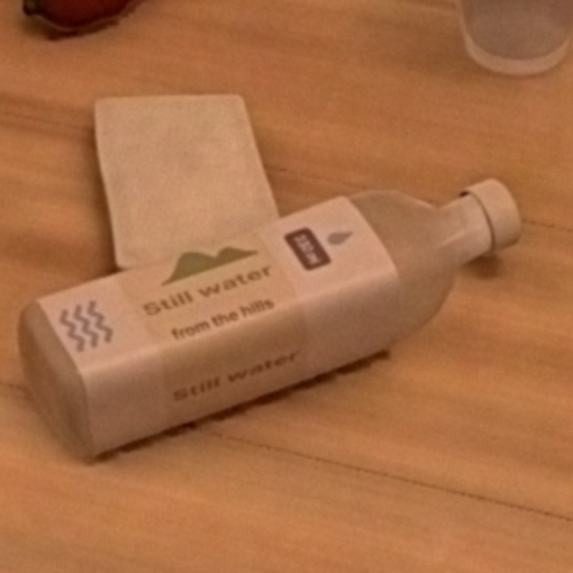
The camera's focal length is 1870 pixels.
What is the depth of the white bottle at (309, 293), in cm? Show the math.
Real span ~ 20.1 cm
Edge pixels: (29, 389), (491, 232)
Apparent span = sqrt((491 - 29)**2 + (389 - 232)**2) = 488 px
Depth = focal length * real span / apparent span = 1870 * 20.1 / 488 = 77.0 cm
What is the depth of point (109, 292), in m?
0.730
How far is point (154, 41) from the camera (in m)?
0.932
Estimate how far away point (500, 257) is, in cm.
81.3
